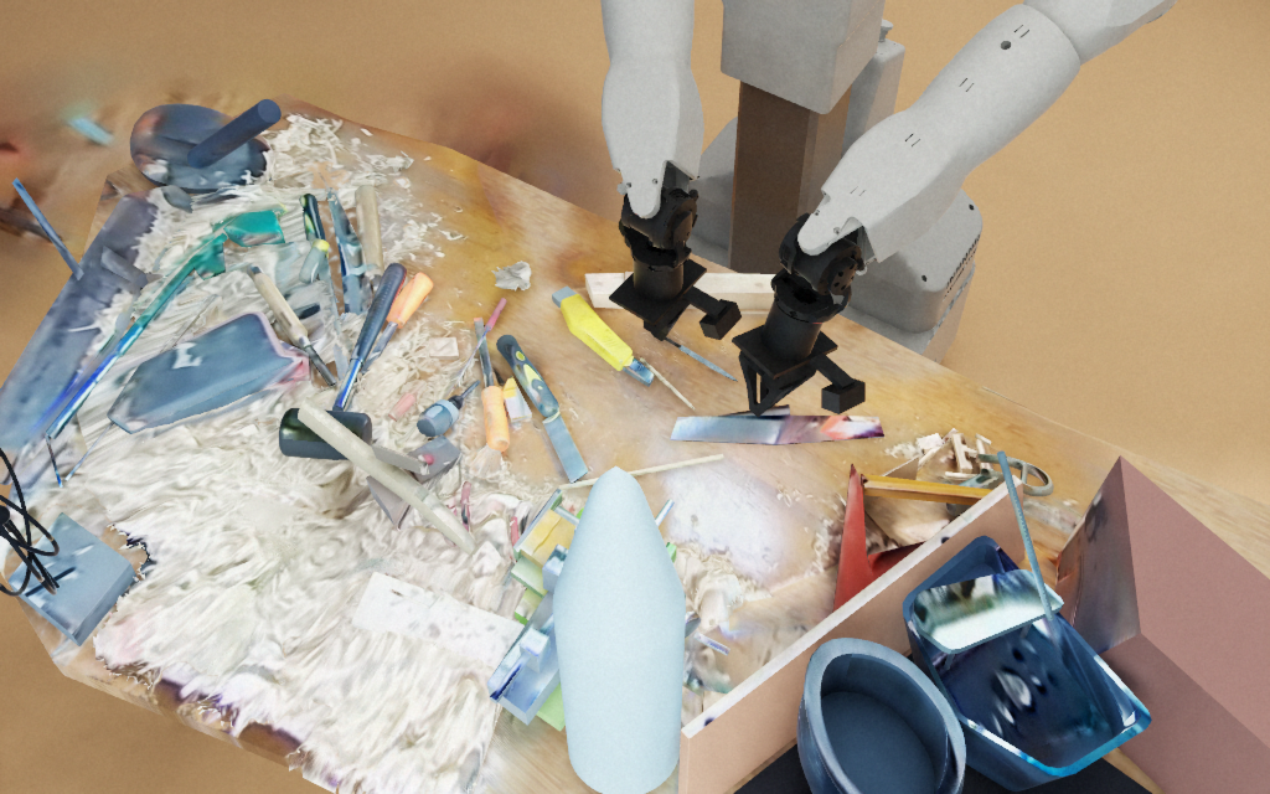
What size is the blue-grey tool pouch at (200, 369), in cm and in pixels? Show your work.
True span ≈ 20.2 cm
Endpoints: (119, 395), (286, 343)
Span in the image = √((286 - 119)² + (395 - 343)²) = 175 px
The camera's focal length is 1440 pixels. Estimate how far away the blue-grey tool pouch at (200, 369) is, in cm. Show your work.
Depth = focal length · true span / span in the image = 1440 · 20.2 / 175 = 166.2 cm
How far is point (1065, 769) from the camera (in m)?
1.297
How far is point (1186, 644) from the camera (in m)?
1.303
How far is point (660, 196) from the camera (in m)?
1.539
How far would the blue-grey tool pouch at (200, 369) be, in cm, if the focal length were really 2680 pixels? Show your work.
Depth = focal length · true span / span in the image = 2680 · 20.2 / 175 = 309.3 cm
